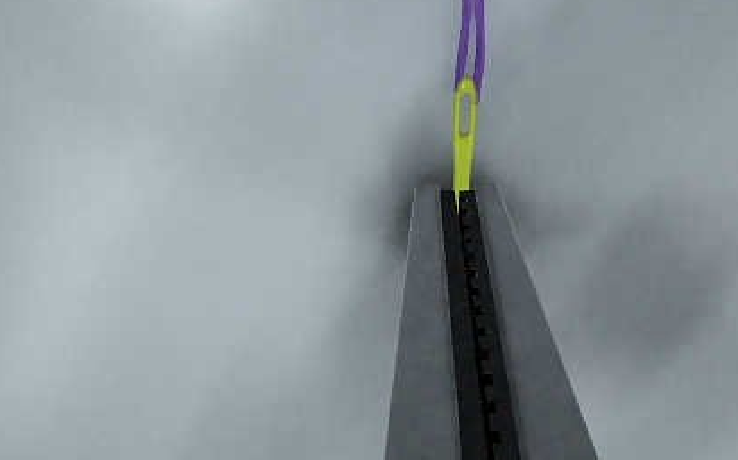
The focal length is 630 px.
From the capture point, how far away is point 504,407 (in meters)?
0.080

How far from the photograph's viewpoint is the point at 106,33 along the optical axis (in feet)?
0.361

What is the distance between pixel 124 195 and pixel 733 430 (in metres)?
0.161

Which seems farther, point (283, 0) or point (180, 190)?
point (180, 190)

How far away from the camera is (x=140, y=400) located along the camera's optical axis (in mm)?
168

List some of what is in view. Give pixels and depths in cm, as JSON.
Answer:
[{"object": "yellow needle", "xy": [468, 144], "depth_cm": 11.6}]

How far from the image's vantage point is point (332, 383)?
0.530ft

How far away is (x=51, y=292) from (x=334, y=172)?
0.072 metres

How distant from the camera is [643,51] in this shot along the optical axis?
0.350ft

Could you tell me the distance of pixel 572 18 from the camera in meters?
0.104

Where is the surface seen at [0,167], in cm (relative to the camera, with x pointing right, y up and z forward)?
(-7.2, 1.3, 12.8)

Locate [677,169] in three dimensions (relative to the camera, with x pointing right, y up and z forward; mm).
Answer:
(62, 12, 121)

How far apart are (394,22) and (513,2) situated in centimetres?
2.1

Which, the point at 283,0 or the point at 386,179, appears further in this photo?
the point at 386,179

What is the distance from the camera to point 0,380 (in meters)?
0.165

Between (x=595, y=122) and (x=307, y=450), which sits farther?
(x=307, y=450)

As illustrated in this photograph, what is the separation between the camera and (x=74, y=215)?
5.29 inches

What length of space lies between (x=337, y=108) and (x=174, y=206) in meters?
0.041
